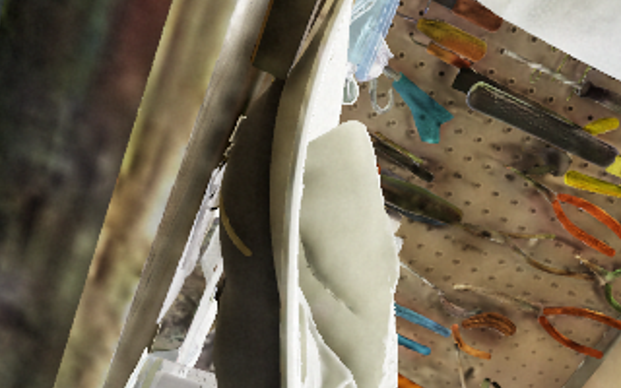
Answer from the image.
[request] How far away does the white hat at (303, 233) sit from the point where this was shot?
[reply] ~362 mm
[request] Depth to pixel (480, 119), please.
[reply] ~860 mm
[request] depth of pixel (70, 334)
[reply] ~283 mm
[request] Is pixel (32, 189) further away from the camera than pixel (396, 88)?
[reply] No
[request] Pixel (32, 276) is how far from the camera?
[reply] ~287 mm
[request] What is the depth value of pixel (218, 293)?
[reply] ~987 mm
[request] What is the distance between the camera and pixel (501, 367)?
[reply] ~972 mm
